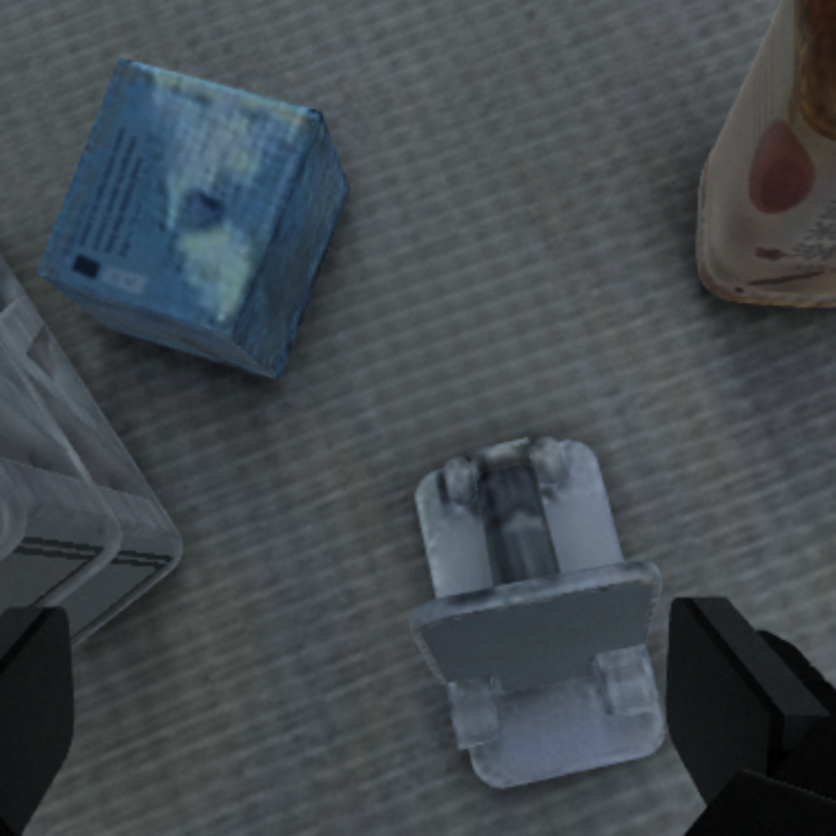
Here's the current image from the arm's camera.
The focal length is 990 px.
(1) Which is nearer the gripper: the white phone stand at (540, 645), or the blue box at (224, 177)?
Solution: That would be the white phone stand.
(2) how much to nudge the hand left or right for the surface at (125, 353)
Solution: Close to 9.7 cm to the left.
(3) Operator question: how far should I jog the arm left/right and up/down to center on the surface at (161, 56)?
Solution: Move 8.8 cm to the left and 12.7 cm up.
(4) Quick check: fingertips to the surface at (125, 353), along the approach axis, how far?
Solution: The surface at (125, 353): 24.1 cm.
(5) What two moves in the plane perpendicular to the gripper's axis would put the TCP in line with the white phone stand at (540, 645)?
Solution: Aligning the claw with the white phone stand at (540, 645) in gripper coordinates takes 4.5 cm to the right and 5.6 cm down.
